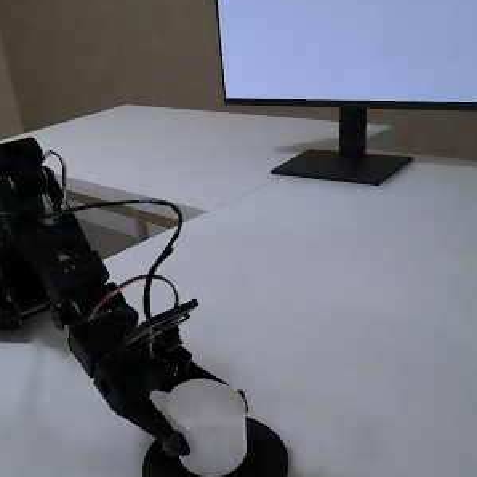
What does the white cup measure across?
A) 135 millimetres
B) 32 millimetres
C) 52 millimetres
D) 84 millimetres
C) 52 millimetres
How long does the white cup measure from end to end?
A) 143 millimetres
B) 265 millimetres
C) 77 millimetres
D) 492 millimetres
C) 77 millimetres
